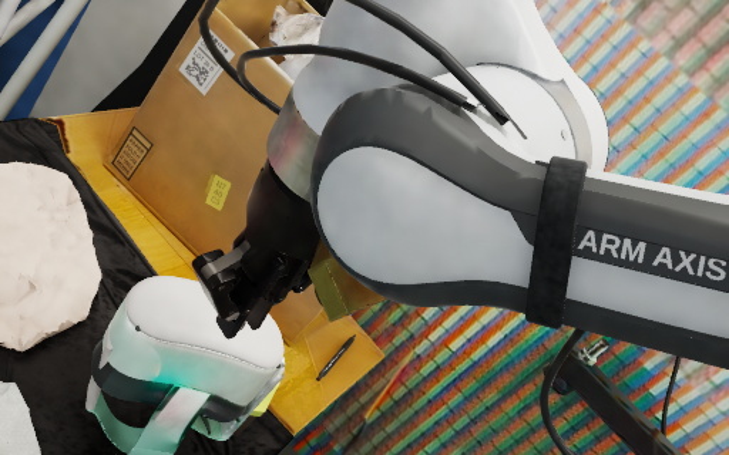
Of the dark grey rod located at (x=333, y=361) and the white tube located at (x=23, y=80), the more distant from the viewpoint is the white tube.
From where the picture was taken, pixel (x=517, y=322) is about 137.9 centimeters away.
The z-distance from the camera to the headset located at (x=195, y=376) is 71.2 centimeters.
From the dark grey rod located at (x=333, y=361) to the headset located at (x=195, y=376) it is 43.1 centimeters.
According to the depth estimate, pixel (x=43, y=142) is 106.0 centimeters from the camera.
